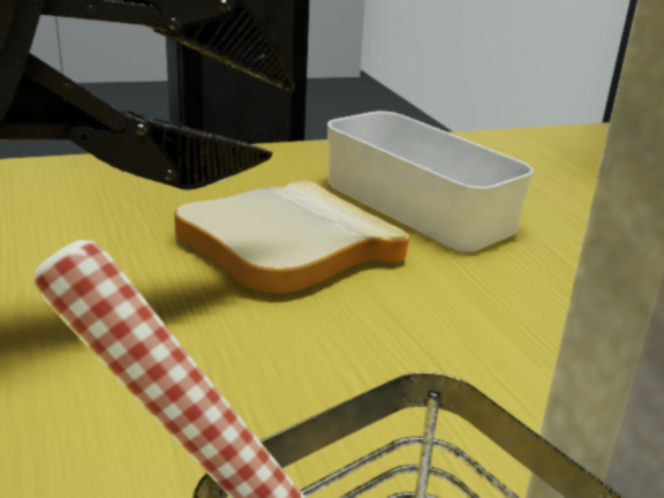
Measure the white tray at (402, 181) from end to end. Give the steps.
True size: about 14.8 cm
Opposite edges: (327, 142), (521, 217)
Apparent size = sqrt((521 - 327)^2 + (217 - 142)^2) = 208 px
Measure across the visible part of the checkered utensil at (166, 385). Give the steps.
True size: about 1.2 cm
Opposite edges: (142, 405), (194, 363)
Apparent size = sqrt((194 - 142)^2 + (405 - 363)^2) = 67 px
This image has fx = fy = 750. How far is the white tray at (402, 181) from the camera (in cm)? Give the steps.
Distance = focal length * true size / apparent size = 750 * 14.8 / 208 = 53.4 cm
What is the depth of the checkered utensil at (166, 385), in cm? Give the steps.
Distance = focal length * true size / apparent size = 750 * 1.2 / 67 = 13.4 cm
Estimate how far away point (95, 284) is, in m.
0.135
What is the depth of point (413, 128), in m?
0.567
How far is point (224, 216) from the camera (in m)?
0.452
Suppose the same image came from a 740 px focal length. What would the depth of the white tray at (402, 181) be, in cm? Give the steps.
Distance = focal length * true size / apparent size = 740 * 14.8 / 208 = 52.7 cm
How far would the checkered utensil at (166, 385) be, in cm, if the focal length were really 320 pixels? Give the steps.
Distance = focal length * true size / apparent size = 320 * 1.2 / 67 = 5.7 cm
